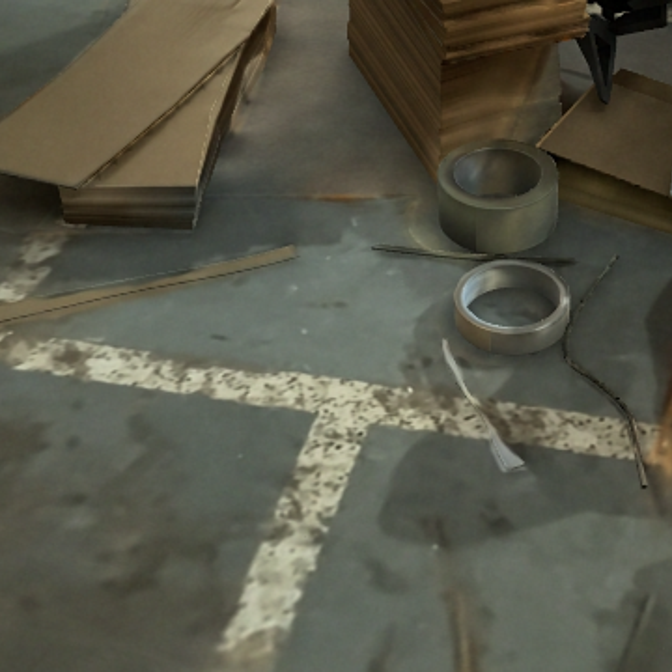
<question>What's the minimum gripper opening that fits around the clear tape roll near (557,327)? A rough figure will do.</question>
<answer>roughly 9 cm</answer>
<question>What's the distance to the tan cardboard near (38,140) from the camera position? A rough figure will do.</question>
<answer>It's about 125 cm away.</answer>
<question>Report the depth value at the clear tape roll near (557,327). A rough figure will do.</question>
<answer>About 111 cm from the camera.</answer>
<question>What's the spatial distance between the tan cardboard near (38,140) and the clear tape roll near (557,327)? A rough figure will do.</question>
<answer>My estimate is 49 cm.</answer>
